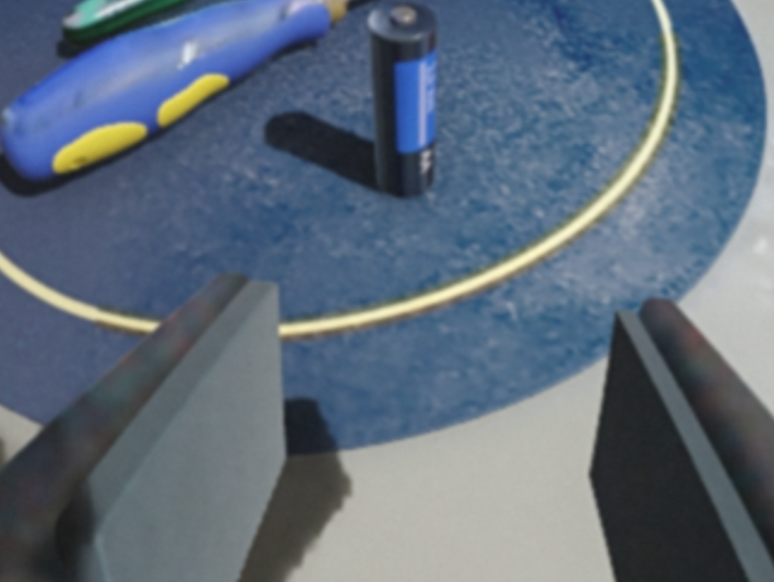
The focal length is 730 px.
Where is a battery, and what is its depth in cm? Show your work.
Position in the image: (412, 82)
Endpoints: (373, 99), (435, 99)
Size in pixels = 435 − 373 = 62 px
True size ≈ 1.3 cm
Depth = focal length × true size / size in pixels = 730 × 1.3 / 62 = 15.3 cm
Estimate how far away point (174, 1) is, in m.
0.21
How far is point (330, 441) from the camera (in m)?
0.15
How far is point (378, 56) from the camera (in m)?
0.14
